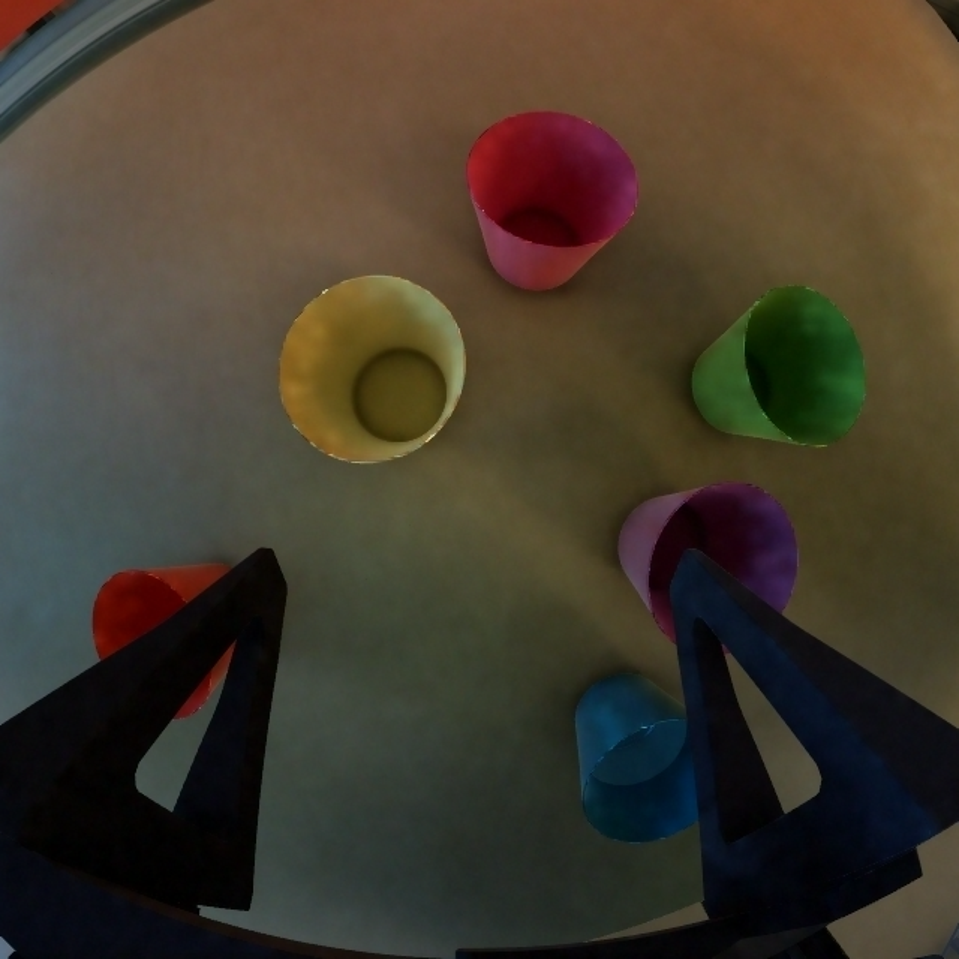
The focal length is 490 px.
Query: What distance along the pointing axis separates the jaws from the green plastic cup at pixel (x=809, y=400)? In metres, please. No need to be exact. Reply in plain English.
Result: The along-axis distance from the fingertips to the green plastic cup at pixel (x=809, y=400) works out to 0.13 metres.
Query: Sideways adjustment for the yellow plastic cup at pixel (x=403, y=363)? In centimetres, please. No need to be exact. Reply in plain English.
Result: The off-center distance of the yellow plastic cup at pixel (x=403, y=363) from the gripper centerline is 4 centimetres left.
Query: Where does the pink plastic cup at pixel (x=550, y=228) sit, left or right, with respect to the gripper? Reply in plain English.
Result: Relative to the end effector, the pink plastic cup at pixel (x=550, y=228) falls on the right.
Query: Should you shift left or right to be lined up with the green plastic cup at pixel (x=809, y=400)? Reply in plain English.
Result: With respect to the fingers, the green plastic cup at pixel (x=809, y=400) is located on the right.
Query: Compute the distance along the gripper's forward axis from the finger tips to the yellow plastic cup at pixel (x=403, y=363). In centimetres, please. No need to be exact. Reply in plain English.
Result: In the pointing direction, the distance still to close between the jaws and the yellow plastic cup at pixel (x=403, y=363) is 18 centimetres.
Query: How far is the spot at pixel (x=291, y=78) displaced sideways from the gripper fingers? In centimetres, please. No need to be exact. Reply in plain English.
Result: For the fingers to line up with the spot at pixel (x=291, y=78), the hand should shift 14 centimetres left.
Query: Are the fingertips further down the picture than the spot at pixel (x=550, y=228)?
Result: Yes.
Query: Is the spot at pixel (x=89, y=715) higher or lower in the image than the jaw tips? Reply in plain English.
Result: The spot at pixel (x=89, y=715) is lower in the image.
